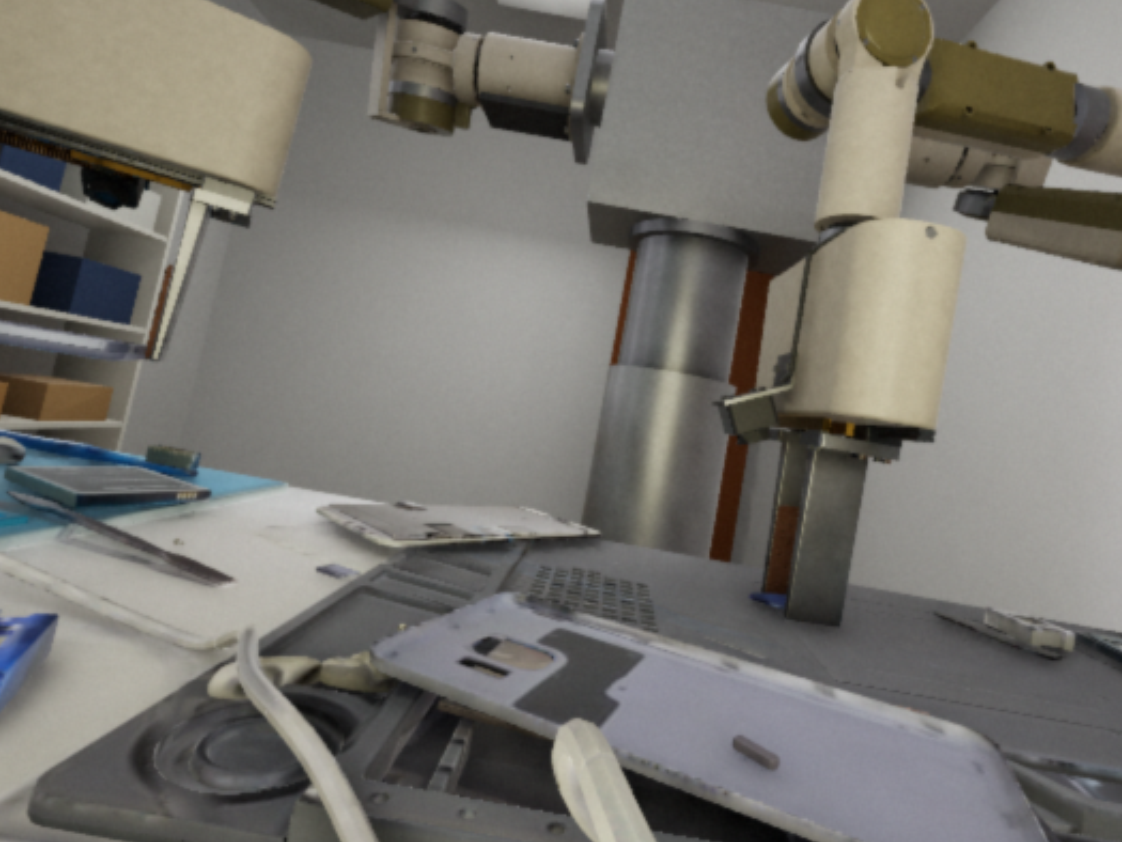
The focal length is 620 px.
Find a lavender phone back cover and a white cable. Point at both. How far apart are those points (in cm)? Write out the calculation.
Lavender phone back cover: pixel (669, 710), depth ≈ 14.7 cm
White cable: pixel (330, 793), depth ≈ 9.8 cm
Offset across the image ≈ 5.9 cm
Depth offset = 14.7 − 9.8 = 4.9 cm
Total distance = √(offset across the image² + depth offset²) = √(5.9² + 4.9²) = 7.7 cm
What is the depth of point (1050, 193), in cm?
65.4
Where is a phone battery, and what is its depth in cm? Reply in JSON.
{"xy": [120, 492], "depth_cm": 27.3}
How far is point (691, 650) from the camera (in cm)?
18.5
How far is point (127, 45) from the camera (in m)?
0.29
